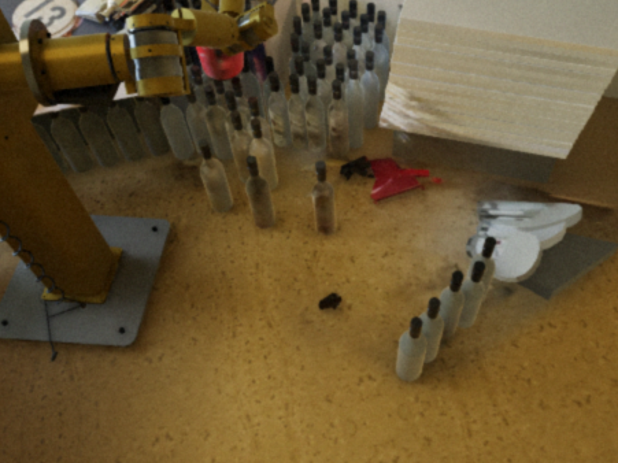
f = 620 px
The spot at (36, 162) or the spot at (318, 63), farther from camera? The spot at (318, 63).
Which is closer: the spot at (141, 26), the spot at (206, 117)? It looks like the spot at (141, 26) is nearer.
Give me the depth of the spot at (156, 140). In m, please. Looks like 2.3m.
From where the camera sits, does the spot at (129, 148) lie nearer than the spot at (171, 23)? no
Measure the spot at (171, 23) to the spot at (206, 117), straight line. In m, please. My estimate is 0.9m.
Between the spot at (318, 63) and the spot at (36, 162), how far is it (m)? Just about 0.9m.
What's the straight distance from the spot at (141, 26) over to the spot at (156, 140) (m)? Just about 1.1m.
